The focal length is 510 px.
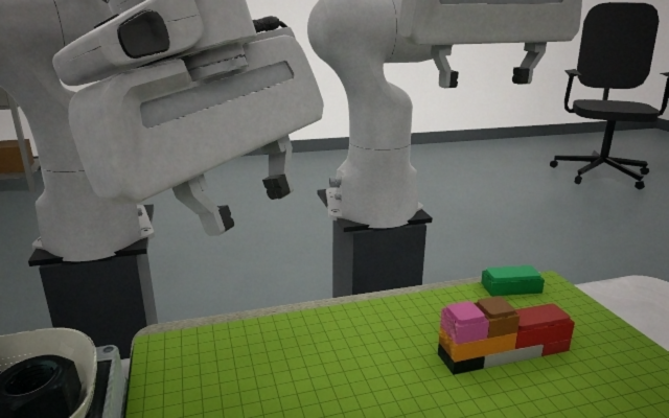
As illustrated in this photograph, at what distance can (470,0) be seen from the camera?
0.519m

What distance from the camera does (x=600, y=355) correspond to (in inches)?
19.51

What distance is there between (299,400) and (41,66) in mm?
567

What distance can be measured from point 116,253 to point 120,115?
1.894 feet

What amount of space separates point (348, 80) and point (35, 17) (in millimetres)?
451

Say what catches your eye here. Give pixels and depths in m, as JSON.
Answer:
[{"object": "grey toy brick", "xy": [527, 352], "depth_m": 0.486}, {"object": "black toy brick", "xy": [451, 365], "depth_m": 0.471}, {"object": "pink toy brick", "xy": [471, 322], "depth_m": 0.456}, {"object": "small red toy brick", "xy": [557, 347], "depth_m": 0.496}, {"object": "orange toy brick", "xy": [487, 349], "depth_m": 0.470}, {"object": "green toy brick", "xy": [501, 276], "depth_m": 0.595}]

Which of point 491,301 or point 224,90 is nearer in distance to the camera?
point 224,90

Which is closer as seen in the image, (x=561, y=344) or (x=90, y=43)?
(x=90, y=43)

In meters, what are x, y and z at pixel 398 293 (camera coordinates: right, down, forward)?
(0.078, 0.103, 0.620)

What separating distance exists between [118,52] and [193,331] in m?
0.330

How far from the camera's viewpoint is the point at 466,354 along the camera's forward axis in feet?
1.525

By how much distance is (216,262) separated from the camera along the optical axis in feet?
7.588

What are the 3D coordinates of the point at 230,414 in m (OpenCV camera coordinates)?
(-0.087, 0.171, 0.423)

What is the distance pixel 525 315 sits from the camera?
19.39 inches

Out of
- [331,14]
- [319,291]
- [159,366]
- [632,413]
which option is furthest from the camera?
[319,291]

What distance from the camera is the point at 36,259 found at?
30.64 inches

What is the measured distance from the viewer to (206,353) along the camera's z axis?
19.54 inches

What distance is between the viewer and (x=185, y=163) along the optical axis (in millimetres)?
326
